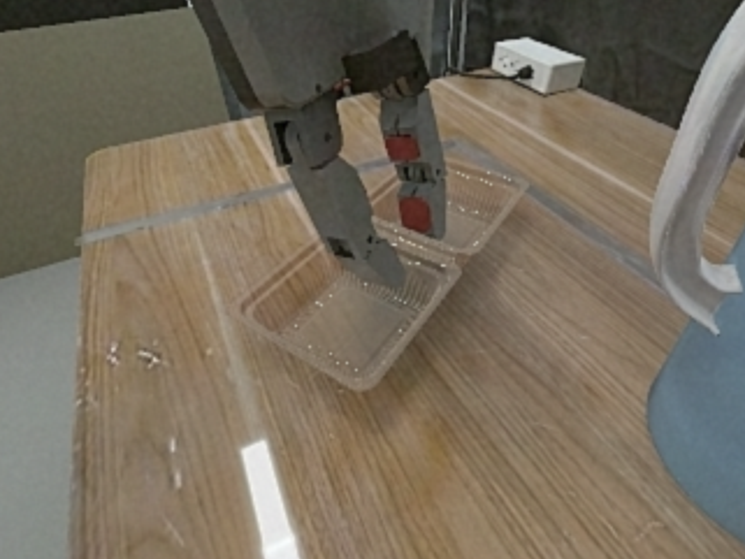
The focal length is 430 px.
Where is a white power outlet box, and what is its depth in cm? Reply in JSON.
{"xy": [555, 70], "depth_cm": 64.7}
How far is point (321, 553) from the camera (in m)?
0.232
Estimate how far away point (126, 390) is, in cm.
31.0
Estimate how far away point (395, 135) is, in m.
0.337
